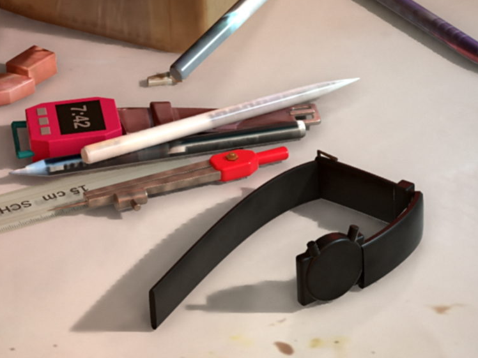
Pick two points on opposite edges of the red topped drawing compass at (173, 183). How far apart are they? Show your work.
Actual size ≈ 9.7 cm
Edges: (90, 207), (288, 151)
Size in pixels = sqrt((288 - 90)^2 + (207 - 151)^2) = 206 px
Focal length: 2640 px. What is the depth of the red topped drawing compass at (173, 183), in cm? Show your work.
Depth = focal length * actual size / size in pixels = 2640 * 9.7 / 206 = 124.3 cm
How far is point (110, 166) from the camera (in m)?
1.20
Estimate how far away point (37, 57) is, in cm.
127.7
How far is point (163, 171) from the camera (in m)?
1.19
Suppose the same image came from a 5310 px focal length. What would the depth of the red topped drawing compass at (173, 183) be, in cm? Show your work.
Depth = focal length * actual size / size in pixels = 5310 * 9.7 / 206 = 250.0 cm
